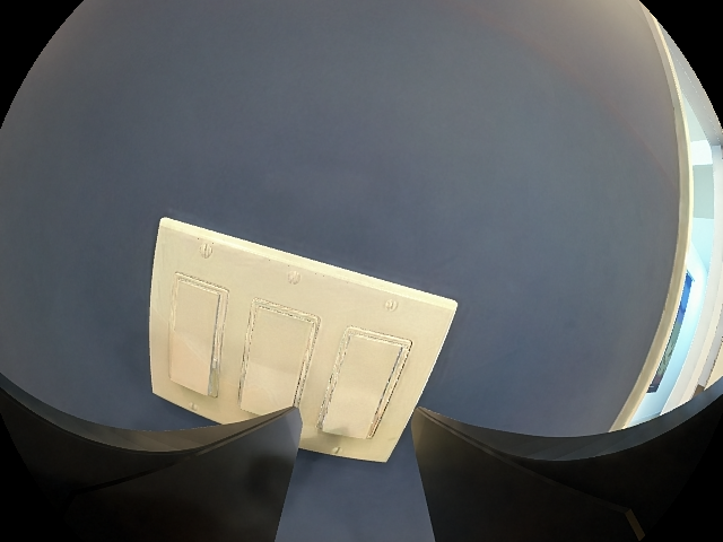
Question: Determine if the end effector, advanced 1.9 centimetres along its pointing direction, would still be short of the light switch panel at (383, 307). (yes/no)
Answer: Yes

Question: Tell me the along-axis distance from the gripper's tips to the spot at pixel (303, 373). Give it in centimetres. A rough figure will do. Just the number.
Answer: 3

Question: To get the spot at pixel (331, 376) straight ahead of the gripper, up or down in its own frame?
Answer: down

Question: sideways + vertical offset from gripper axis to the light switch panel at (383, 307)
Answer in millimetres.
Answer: 12 to the right, 24 up

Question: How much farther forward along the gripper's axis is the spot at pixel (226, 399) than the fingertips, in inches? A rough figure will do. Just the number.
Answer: 1

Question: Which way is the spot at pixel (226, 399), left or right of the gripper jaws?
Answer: left

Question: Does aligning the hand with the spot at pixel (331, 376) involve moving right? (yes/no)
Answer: No

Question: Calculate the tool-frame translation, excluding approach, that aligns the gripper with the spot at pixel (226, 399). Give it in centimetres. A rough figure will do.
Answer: 7 to the left, 3 down

